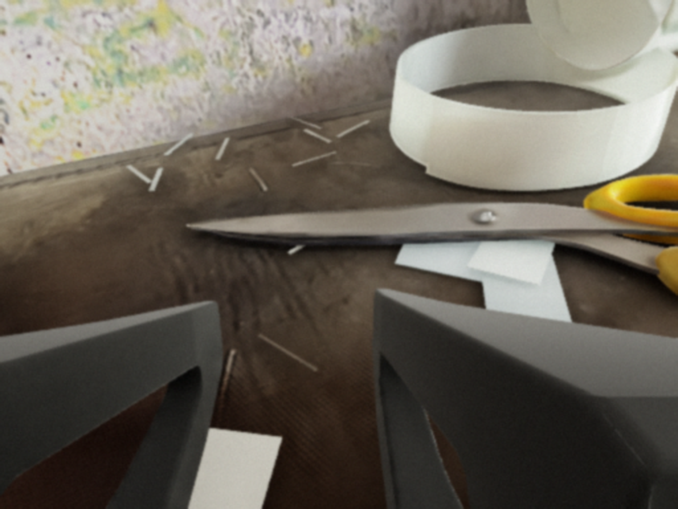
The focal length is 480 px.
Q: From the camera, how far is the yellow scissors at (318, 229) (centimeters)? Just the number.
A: 20.3
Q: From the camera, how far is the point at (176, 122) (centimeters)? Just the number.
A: 30.6
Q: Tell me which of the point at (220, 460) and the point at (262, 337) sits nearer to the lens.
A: point at (220, 460)
